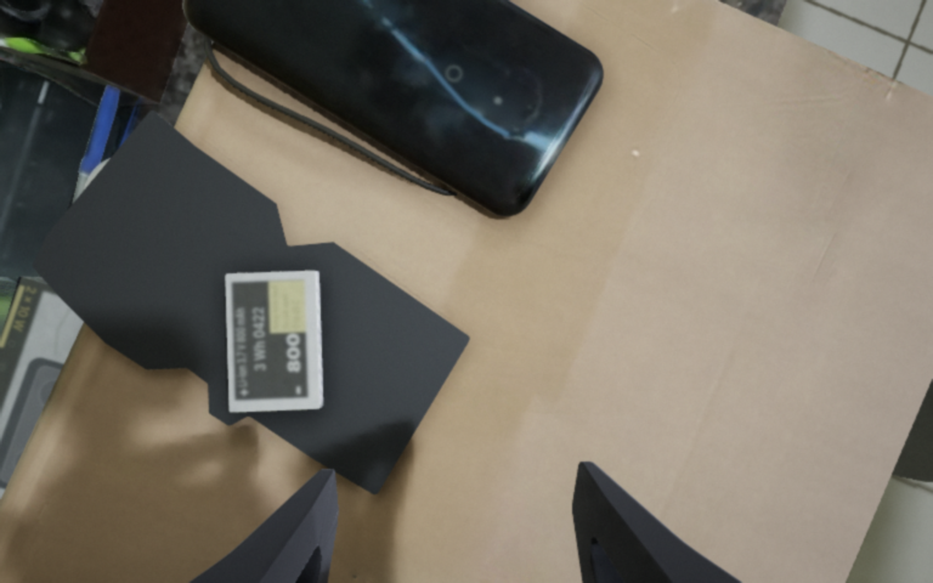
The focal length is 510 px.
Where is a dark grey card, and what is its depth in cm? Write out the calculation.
Location: (139, 242)
Edge pixels: (82, 193), (415, 431)
Span in the image = √((415 - 82)² + (431 - 193)²) = 409 px
Actual span ≈ 15.3 cm
Depth = focal length × actual span / span in the image = 510 × 15.3 / 409 = 19.1 cm
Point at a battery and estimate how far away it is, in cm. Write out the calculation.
Location: (275, 305)
Edge pixels: (271, 272), (276, 410)
Span in the image = √((276 - 271)² + (410 - 272)²) = 138 px
Actual span ≈ 5.0 cm
Depth = focal length × actual span / span in the image = 510 × 5.0 / 138 = 18.5 cm
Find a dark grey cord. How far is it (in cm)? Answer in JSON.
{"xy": [311, 122], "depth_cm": 18.7}
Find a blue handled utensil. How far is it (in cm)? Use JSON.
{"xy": [97, 131], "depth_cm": 42.2}
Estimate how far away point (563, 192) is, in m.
0.196
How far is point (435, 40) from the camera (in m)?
0.188
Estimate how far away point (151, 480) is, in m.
0.192
